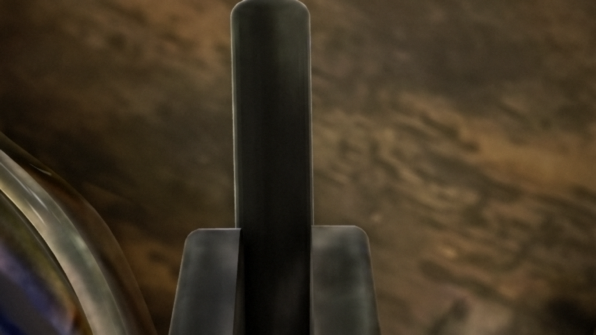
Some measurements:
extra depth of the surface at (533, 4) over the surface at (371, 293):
9.0 centimeters
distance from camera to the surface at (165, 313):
16.5 centimeters
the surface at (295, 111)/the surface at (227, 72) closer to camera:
the surface at (295, 111)
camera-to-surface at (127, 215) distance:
16.4 centimeters
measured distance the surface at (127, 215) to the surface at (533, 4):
10.9 centimeters
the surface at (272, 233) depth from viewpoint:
8.0 centimeters
